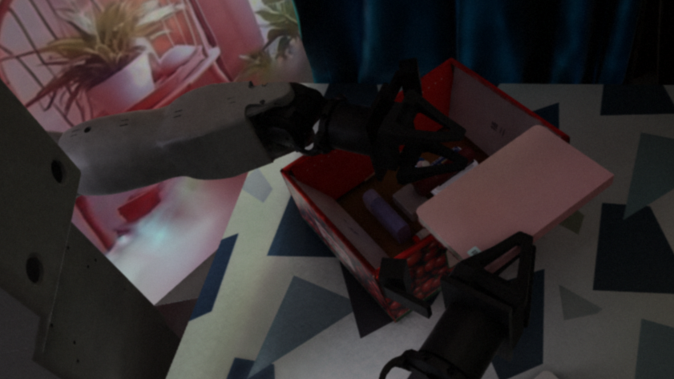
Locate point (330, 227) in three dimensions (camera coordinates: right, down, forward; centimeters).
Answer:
(-0.8, 4.6, 77.0)

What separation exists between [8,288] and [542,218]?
1.620ft

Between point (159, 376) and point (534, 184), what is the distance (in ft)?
1.925

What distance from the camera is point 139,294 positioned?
2.937 ft

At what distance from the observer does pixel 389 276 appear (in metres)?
0.604

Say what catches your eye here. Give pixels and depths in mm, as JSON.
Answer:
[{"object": "lavender tube", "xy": [397, 230], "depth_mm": 847}]

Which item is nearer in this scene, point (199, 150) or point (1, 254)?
point (1, 254)

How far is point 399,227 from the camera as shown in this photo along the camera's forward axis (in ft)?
2.781

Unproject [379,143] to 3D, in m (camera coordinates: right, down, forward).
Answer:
(0.047, -0.051, 0.707)

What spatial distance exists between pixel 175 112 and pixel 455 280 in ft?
1.408

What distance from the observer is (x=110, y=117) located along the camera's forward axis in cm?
82.9

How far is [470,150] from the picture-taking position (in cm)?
88.8

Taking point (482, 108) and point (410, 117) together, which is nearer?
point (410, 117)

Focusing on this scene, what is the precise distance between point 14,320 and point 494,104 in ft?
2.064

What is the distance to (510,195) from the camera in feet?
2.119

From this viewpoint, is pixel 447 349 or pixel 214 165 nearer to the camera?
pixel 447 349

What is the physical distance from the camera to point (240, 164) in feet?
2.634

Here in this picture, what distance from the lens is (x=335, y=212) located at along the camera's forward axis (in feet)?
2.758
